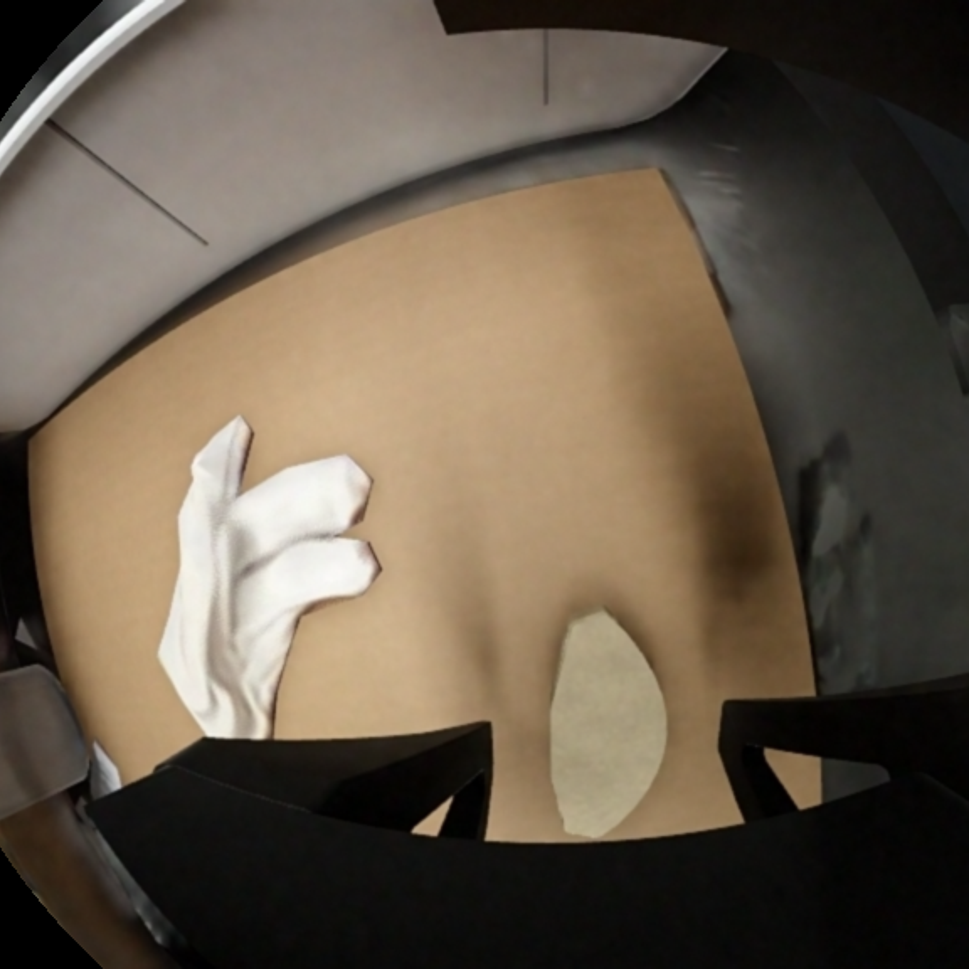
- How distant is the beige block at (x=611, y=710) from the gripper fingertips? No need to be exact. Spell it out.
- one centimetre
- What's the distance between the gripper's fingertips and the loose white glove at (x=253, y=545)? No need to be exact. Spell it out.
- eleven centimetres
- Out of the spot at (x=863, y=207) and the spot at (x=783, y=778), which is closer to the end effector?
- the spot at (x=783, y=778)
- the depth at the spot at (x=700, y=747)? No need to be exact. Spell it out.
- eleven centimetres
- sideways and vertical correction to aim the gripper at the spot at (x=700, y=747)? No need to be exact. Spell it out.
- right: three centimetres / down: two centimetres
